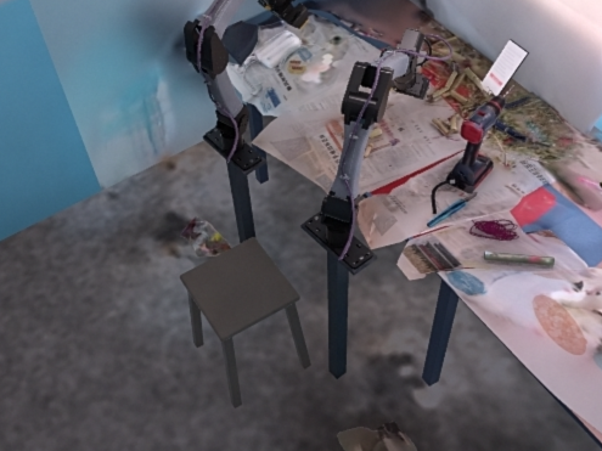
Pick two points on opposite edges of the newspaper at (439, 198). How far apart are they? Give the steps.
Real size: about 51.0 cm
Edges: (361, 230), (534, 161)
Apparent size = sqrt((534 - 361)^2 + (230 - 161)^2) = 186 px
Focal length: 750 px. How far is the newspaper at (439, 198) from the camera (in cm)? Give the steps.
Depth = focal length * real size / apparent size = 750 * 51.0 / 186 = 205.6 cm
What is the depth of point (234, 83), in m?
2.447
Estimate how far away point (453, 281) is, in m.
1.875
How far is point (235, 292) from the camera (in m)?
2.320
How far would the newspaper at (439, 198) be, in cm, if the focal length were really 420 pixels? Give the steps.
Depth = focal length * real size / apparent size = 420 * 51.0 / 186 = 115.2 cm
